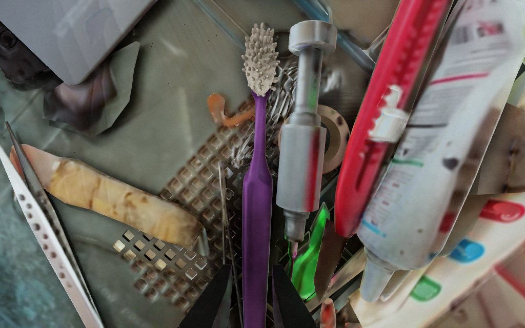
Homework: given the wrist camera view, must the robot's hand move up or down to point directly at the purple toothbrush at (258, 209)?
up
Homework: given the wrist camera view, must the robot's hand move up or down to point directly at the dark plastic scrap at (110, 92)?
up
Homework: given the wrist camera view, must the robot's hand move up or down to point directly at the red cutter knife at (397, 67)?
up
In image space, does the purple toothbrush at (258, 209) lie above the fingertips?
yes
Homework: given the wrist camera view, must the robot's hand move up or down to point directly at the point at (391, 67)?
up
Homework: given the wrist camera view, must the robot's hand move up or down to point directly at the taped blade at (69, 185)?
up
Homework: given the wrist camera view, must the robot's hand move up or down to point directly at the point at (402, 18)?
up
